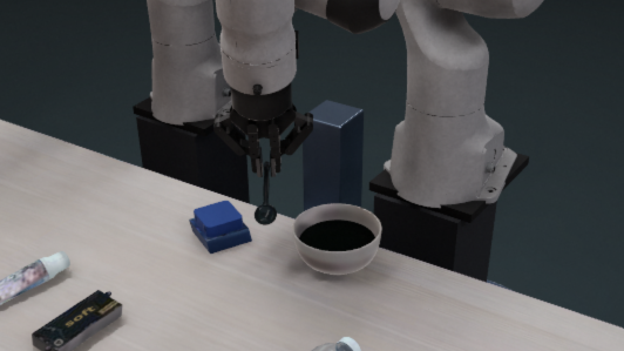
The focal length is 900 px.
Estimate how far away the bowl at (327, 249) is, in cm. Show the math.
Physical size ≈ 11.3 cm
Edge pixels: (293, 238), (379, 238)
Size in the image = 379 − 293 = 86 px
Depth = focal length × physical size / size in the image = 900 × 11.3 / 86 = 118.3 cm
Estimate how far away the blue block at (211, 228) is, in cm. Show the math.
Physical size ≈ 7.3 cm
Edge pixels: (194, 234), (242, 219)
Size in the image = √((242 − 194)² + (234 − 219)²) = 50 px
Depth = focal length × physical size / size in the image = 900 × 7.3 / 50 = 131.4 cm
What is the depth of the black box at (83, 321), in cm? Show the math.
Physical size ≈ 11.3 cm
Edge pixels: (40, 350), (115, 300)
Size in the image = √((115 − 40)² + (350 − 300)²) = 90 px
Depth = focal length × physical size / size in the image = 900 × 11.3 / 90 = 113.0 cm
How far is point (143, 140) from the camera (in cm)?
164.7
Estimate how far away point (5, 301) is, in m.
1.177
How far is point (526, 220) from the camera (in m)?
2.541
